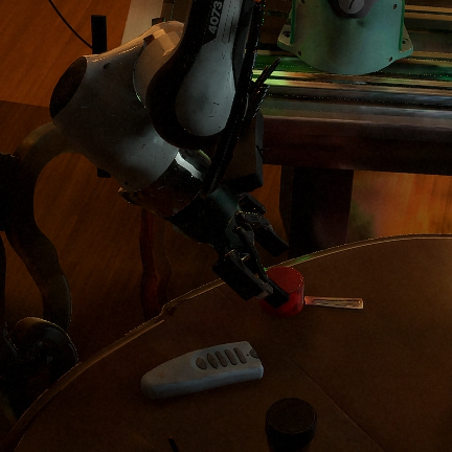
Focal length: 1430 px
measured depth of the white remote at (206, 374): 1.5 meters.
